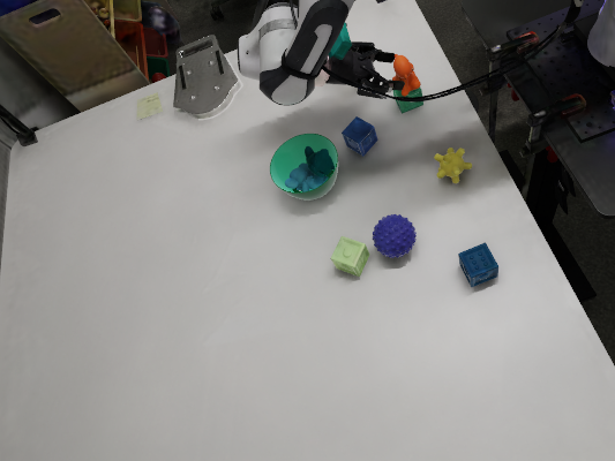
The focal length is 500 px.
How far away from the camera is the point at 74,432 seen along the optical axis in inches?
41.04

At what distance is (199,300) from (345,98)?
59.1 cm

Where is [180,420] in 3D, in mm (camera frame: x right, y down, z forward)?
(-247, 370, 989)

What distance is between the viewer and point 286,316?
1.02 m

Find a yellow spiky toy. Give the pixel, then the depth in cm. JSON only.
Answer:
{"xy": [449, 161], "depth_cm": 99.9}

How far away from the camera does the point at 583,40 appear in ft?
3.05

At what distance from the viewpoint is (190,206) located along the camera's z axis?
121.3 cm

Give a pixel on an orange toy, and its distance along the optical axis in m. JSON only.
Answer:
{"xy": [413, 82], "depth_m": 1.094}

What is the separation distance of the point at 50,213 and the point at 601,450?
1.32 m

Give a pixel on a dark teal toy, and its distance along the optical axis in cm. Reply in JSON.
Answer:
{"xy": [323, 165], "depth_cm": 109.0}

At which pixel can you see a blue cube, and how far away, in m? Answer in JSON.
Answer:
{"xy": [365, 134], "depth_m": 1.093}

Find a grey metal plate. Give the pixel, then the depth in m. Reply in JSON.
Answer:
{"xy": [201, 92], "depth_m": 1.346}

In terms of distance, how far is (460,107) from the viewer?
43.98 inches

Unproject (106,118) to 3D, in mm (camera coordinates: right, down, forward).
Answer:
(-566, -318, 1439)

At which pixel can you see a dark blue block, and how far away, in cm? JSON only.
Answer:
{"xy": [480, 271], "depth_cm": 88.9}

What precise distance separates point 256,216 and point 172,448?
0.51 m

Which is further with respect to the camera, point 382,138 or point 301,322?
point 382,138

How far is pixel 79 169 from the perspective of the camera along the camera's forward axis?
1.38 metres

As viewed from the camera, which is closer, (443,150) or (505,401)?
(505,401)

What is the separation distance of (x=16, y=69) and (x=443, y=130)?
160.5 centimetres

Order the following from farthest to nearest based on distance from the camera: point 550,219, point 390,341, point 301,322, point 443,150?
1. point 550,219
2. point 443,150
3. point 301,322
4. point 390,341

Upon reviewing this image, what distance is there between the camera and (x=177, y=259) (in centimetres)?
115.7

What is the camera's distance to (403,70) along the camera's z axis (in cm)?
105.4
